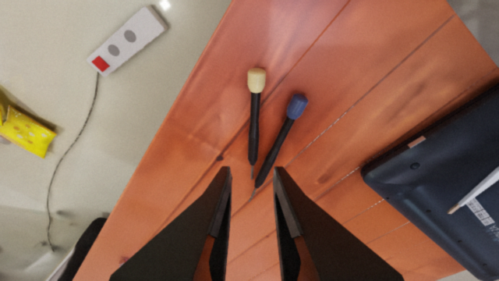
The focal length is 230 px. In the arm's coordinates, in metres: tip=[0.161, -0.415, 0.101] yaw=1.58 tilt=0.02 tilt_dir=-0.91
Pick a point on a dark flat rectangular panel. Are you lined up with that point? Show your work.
Dark flat rectangular panel: at (391, 153)
Spot straight below the gripper: (252, 119)
Offset right in the image ~ 0.124 m
Offset up in the image ~ -0.033 m
Image right, in the arm's axes = (cos(yaw), sin(yaw)) = (cos(1.58), sin(1.58)) = (-0.009, 1.000)
Image up, in the arm's axes = (-sin(yaw), cos(yaw)) = (-1.000, -0.009)
Move = offset right * image right + offset up * image up = 0.124 * (-0.009, 1.000) + (-0.033) * (-1.000, -0.009) = (0.032, 0.124) m
New position = tip + move = (0.161, -0.415) + (0.032, 0.124) = (0.193, -0.291) m
Length of the move = sqrt(0.032**2 + 0.124**2) = 0.128 m
Lined up (within 0.02 m)? 0.128 >= 0.02, so no
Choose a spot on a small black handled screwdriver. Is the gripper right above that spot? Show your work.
Small black handled screwdriver: at (300, 104)
Spot straight below the gripper: (252, 119)
Offset right in the image ~ 0.036 m
Offset up in the image ~ 0.016 m
Image right, in the arm's axes = (cos(yaw), sin(yaw)) = (cos(1.58), sin(1.58)) = (-0.009, 1.000)
Image up, in the arm's axes = (-sin(yaw), cos(yaw)) = (-1.000, -0.009)
Move = offset right * image right + offset up * image up = 0.036 * (-0.009, 1.000) + 0.016 * (-1.000, -0.009) = (-0.016, 0.036) m
New position = tip + move = (0.161, -0.415) + (-0.016, 0.036) = (0.145, -0.379) m
Length of the move = sqrt((-0.016)**2 + 0.036**2) = 0.039 m
Lined up (within 0.02 m)? 0.039 >= 0.02, so no
